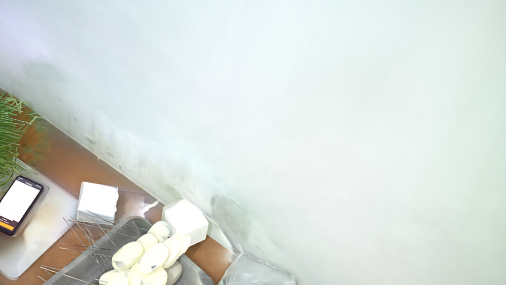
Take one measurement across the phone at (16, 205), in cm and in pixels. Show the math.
True span ≈ 7.9 cm
Edges: (3, 196), (28, 213)
Span in the image = √((28 − 3)² + (213 − 196)²) = 30 px
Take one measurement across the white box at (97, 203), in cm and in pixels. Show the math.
True span ≈ 9.3 cm
Edges: (78, 201), (116, 206)
Span in the image = √((116 − 78)² + (206 − 201)²) = 38 px
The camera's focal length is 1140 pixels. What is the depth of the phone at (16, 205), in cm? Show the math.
Depth = focal length × true span ÷ span in the image = 1140 × 7.9 ÷ 30 = 300.2 cm
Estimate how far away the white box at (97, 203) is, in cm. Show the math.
Depth = focal length × true span ÷ span in the image = 1140 × 9.3 ÷ 38 = 279.0 cm
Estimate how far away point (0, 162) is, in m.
2.881
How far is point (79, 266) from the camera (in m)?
2.725
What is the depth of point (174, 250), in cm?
273.8
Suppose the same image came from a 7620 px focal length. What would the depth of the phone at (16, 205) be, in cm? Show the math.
Depth = focal length × true span ÷ span in the image = 7620 × 7.9 ÷ 30 = 2006.6 cm
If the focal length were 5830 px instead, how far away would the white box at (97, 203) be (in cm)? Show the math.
Depth = focal length × true span ÷ span in the image = 5830 × 9.3 ÷ 38 = 1426.8 cm
